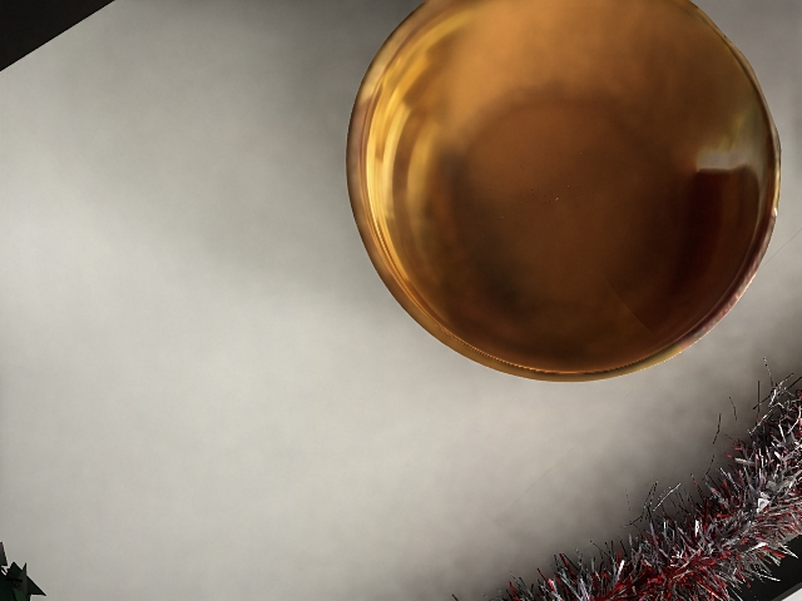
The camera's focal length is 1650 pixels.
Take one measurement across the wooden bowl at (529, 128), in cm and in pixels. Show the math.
Real size ~ 29.4 cm
Edges: (348, 190), (780, 190)
Apparent size = 780 - 348 = 432 px
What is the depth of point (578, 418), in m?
1.253
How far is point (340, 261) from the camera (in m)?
1.282
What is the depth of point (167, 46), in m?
1.314
